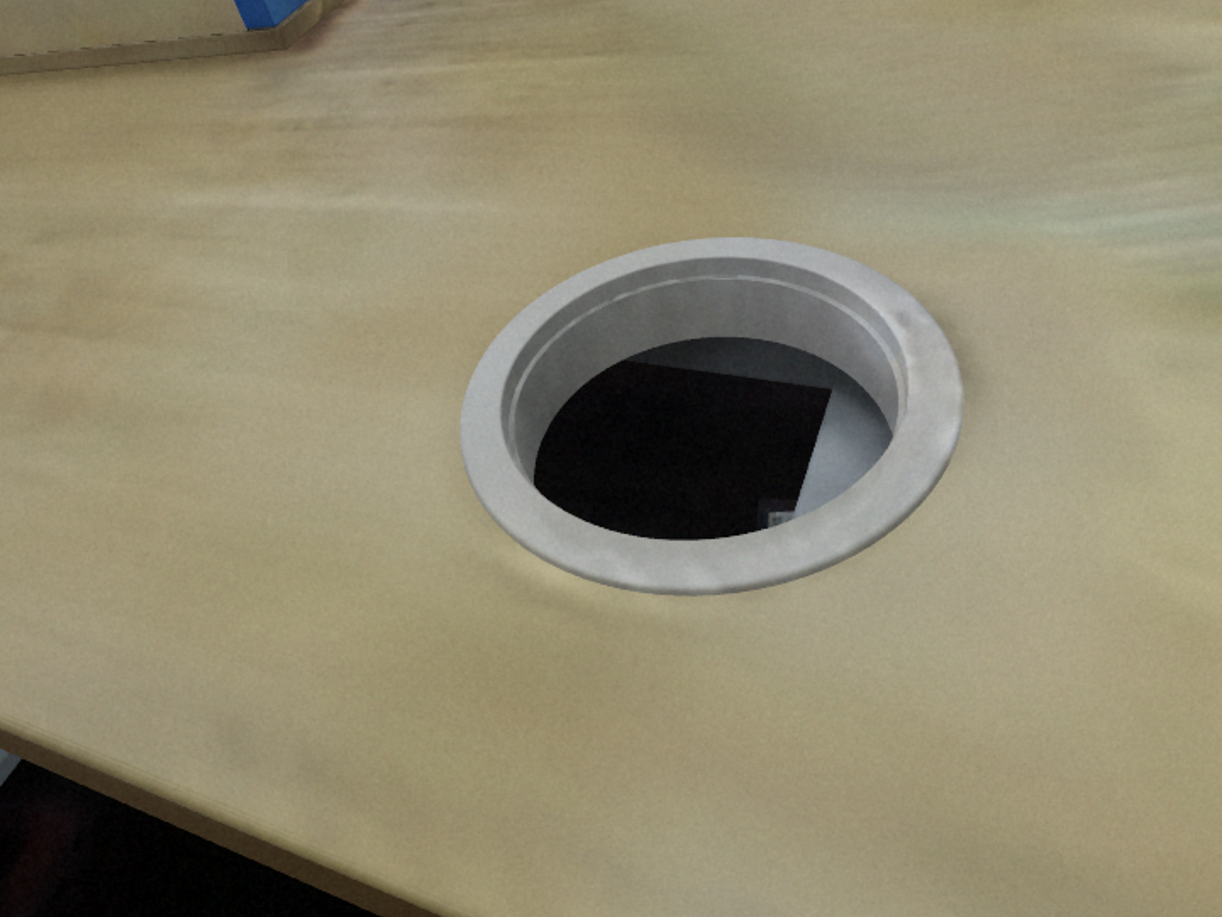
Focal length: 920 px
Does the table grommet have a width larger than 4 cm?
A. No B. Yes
B
